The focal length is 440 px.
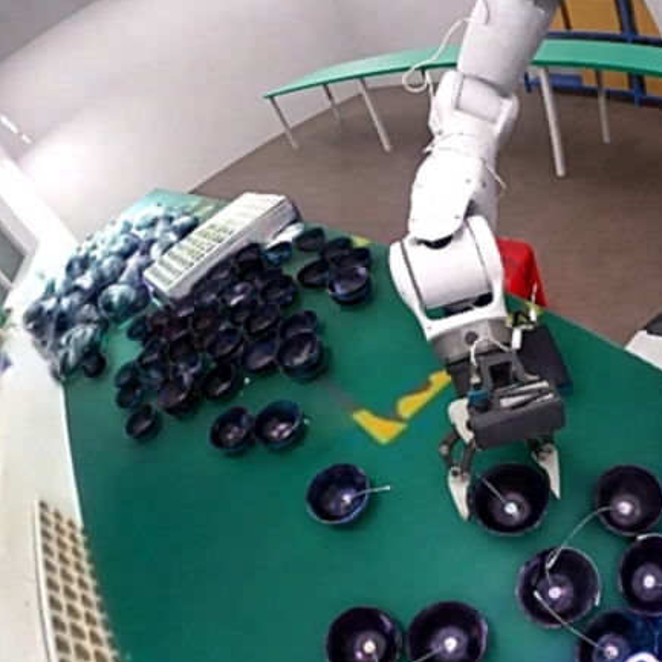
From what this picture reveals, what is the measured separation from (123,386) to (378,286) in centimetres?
57.5

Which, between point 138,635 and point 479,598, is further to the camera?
point 138,635

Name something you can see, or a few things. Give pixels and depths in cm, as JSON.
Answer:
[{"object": "white tray", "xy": [220, 237], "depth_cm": 111.1}, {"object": "beige grid tray", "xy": [69, 563], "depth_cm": 54.2}]

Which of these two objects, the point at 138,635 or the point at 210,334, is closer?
the point at 138,635

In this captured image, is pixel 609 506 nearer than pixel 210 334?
Yes

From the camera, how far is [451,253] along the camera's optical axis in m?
0.385

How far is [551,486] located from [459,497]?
9.0cm

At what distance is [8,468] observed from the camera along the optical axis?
594 mm

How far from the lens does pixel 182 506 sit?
0.593m

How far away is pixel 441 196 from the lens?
15.98 inches

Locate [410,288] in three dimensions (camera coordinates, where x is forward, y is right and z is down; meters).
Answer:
(0.402, 0.073, -0.041)

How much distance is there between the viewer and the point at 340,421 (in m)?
0.597

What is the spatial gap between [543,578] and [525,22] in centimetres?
60.6

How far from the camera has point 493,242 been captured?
0.375 meters

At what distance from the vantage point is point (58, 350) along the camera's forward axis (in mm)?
1154

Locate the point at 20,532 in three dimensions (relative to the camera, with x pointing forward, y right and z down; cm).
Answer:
(49.7, -48.4, 28.1)

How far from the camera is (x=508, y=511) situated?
382mm

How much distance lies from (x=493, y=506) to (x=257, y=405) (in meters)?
0.414
